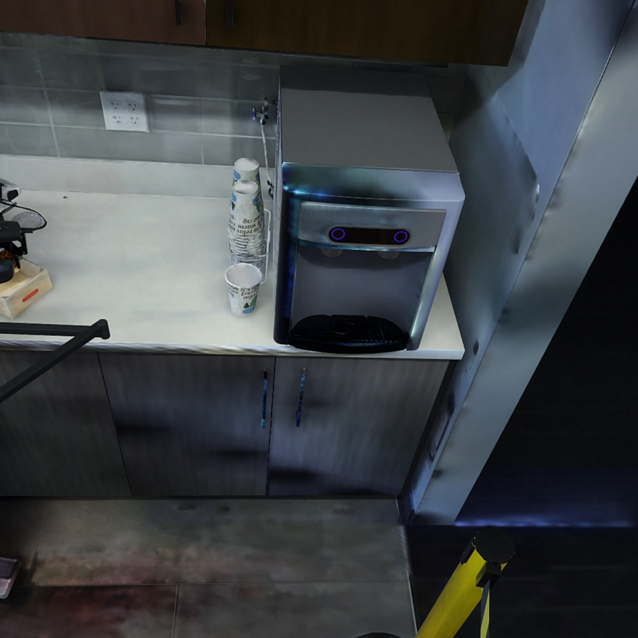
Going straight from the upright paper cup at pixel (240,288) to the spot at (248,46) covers 0.53 m.
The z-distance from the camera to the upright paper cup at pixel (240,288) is 1.49 m.
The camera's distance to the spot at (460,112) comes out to 1.74 m.
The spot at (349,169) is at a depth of 1.27 m.
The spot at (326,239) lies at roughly 1.28 m from the camera.
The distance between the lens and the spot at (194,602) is 1.92 m.
